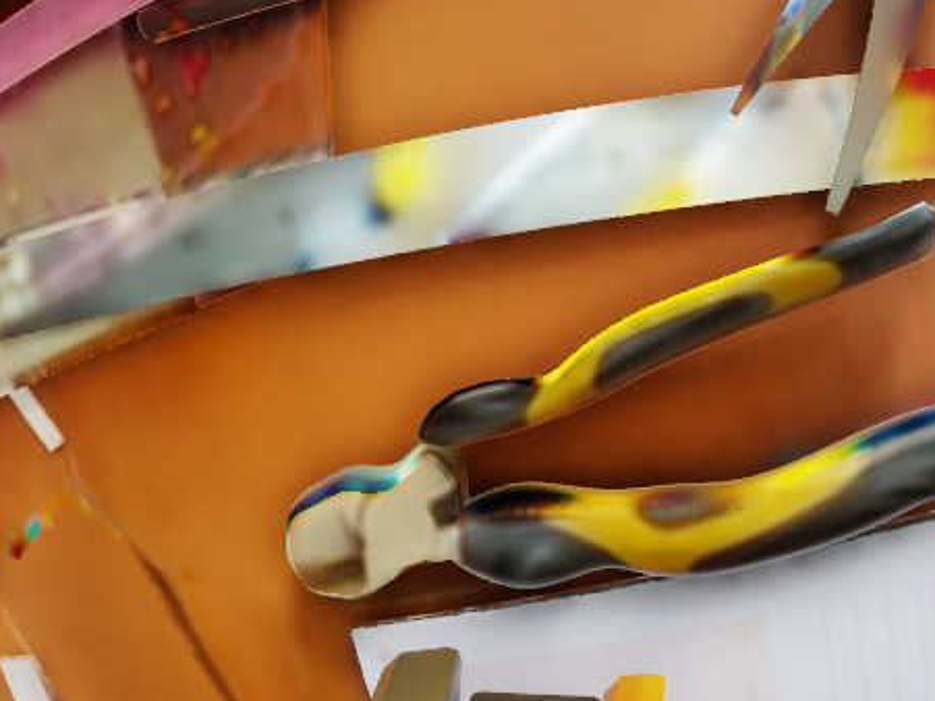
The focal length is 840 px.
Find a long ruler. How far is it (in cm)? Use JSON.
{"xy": [262, 233], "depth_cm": 19.1}
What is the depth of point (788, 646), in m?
0.177
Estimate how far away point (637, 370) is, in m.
0.172
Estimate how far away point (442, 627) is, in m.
0.197
